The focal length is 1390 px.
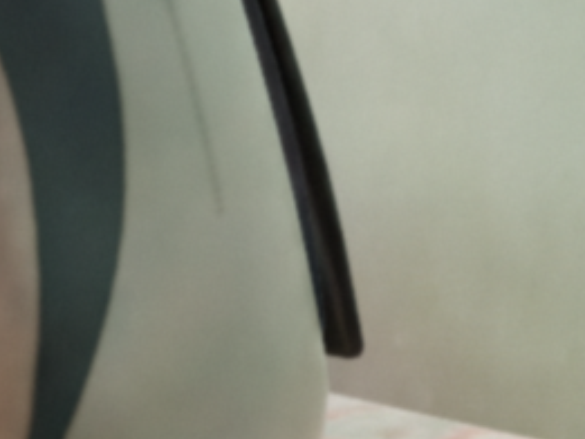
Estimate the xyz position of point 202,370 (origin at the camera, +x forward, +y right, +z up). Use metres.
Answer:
(0.268, -0.017, -0.029)

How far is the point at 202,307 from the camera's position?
0.265 m

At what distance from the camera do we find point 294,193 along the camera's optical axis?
282 millimetres

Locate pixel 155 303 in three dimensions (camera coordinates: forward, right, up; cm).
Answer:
(25.8, -2.5, -1.6)

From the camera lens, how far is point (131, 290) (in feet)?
0.836

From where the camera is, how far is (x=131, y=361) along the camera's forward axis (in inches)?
10.10

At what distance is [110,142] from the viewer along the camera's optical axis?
0.248 metres

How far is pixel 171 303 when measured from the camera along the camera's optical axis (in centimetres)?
26.1

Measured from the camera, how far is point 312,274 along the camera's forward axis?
0.960 feet

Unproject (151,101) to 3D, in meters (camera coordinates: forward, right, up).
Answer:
(0.250, -0.024, 0.020)

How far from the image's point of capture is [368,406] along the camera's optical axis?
1.438ft

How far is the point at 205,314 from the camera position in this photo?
0.266 meters

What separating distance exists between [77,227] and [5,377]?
29 mm
